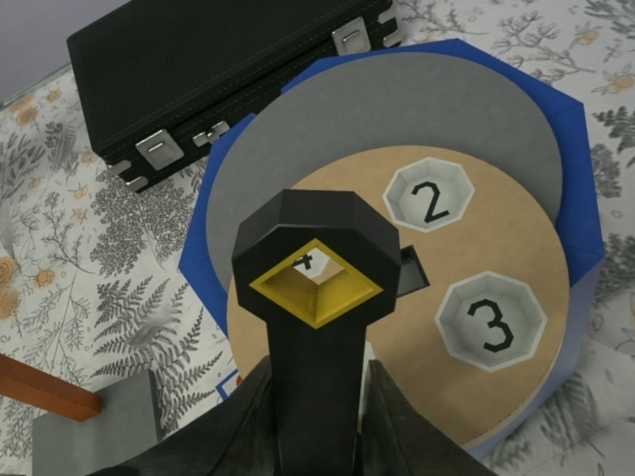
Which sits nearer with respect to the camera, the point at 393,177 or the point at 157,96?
the point at 393,177

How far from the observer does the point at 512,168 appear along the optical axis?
0.741 ft

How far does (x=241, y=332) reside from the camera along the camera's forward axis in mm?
213

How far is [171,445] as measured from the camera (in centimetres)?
8.4

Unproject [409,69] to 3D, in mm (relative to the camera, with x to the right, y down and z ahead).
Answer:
(46, -84, 272)

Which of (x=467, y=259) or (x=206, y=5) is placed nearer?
(x=467, y=259)

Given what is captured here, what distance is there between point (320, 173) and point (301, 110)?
5.5 cm

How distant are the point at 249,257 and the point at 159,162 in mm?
423

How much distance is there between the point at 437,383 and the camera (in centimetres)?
18.0

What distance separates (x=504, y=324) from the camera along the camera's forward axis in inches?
7.43

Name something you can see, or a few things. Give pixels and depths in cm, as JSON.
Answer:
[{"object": "black handle", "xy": [320, 411], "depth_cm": 13.0}]

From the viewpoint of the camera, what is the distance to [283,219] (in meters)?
0.091

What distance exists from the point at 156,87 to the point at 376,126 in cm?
29.9

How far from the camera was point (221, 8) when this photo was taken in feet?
1.710

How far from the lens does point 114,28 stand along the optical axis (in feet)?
1.845

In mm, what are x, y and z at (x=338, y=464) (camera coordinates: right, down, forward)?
(6, 61, 149)

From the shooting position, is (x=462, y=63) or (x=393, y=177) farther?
(x=462, y=63)

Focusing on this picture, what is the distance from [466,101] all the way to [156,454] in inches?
8.49
